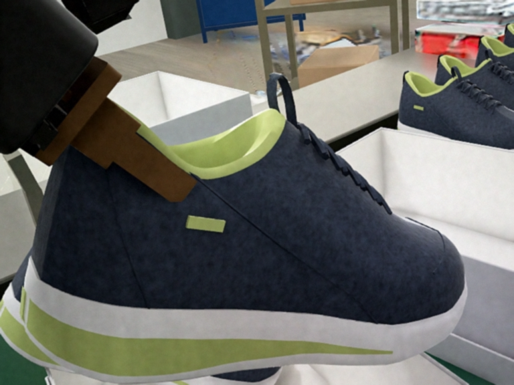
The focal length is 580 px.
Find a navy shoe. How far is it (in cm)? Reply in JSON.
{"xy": [114, 294], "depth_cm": 22.8}
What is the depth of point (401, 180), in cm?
78.4
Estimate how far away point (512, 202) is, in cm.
67.6
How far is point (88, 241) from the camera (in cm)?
22.6
